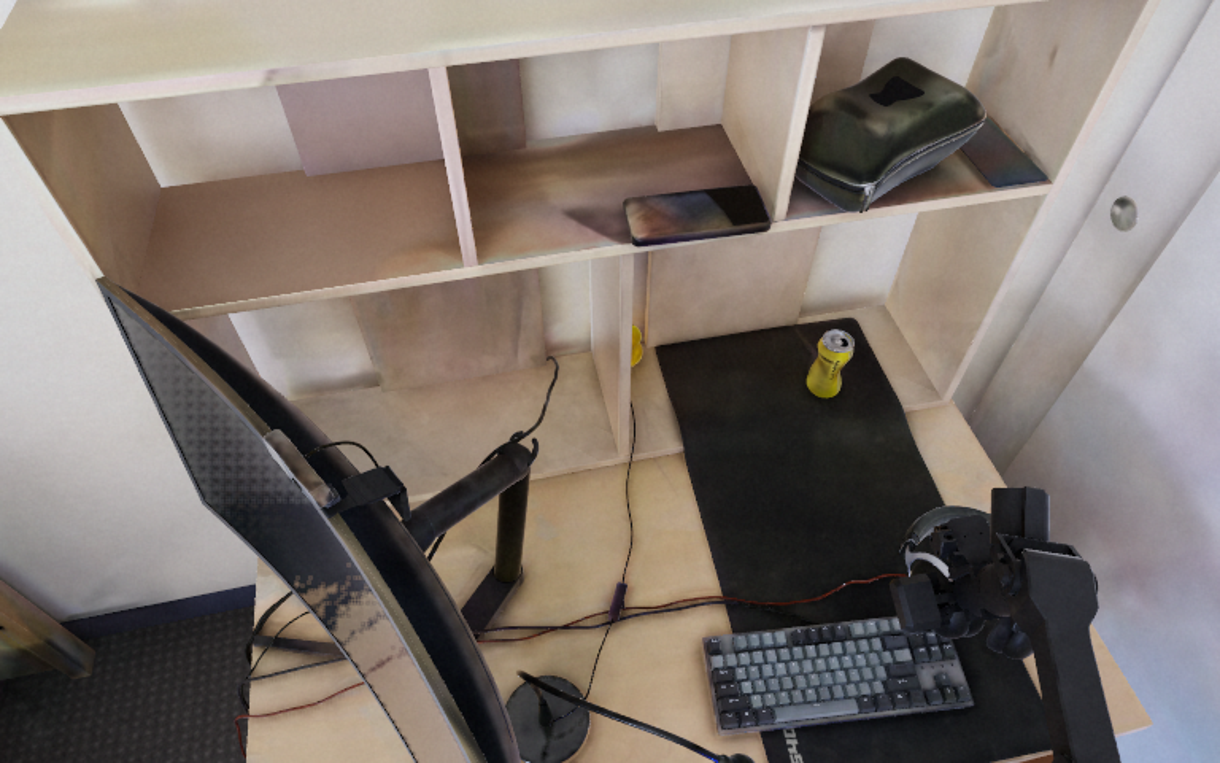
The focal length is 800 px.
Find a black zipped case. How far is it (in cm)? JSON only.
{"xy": [858, 135], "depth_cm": 96.0}
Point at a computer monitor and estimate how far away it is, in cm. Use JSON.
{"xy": [367, 574], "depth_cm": 65.9}
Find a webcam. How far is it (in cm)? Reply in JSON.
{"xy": [386, 487], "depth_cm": 73.6}
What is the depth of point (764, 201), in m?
1.050
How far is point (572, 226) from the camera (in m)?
1.027
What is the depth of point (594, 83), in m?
1.135
